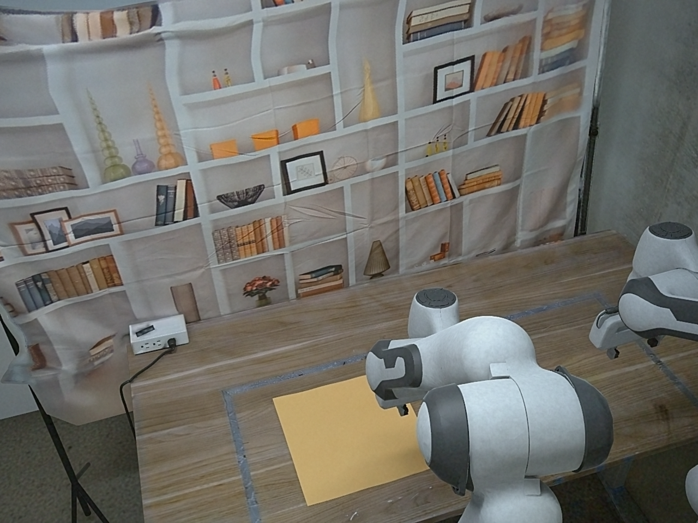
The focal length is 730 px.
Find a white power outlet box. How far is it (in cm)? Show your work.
Location: (157, 336)
Edge pixels: (130, 340), (186, 329)
Span in the image = √((186 − 130)² + (340 − 329)²) = 57 px
Real span ≈ 14.0 cm
Distance from the camera = focal length × real span ÷ span in the image = 730 × 14.0 ÷ 57 = 179.3 cm
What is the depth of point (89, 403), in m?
1.98
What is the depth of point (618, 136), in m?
2.13
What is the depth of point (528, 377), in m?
0.83
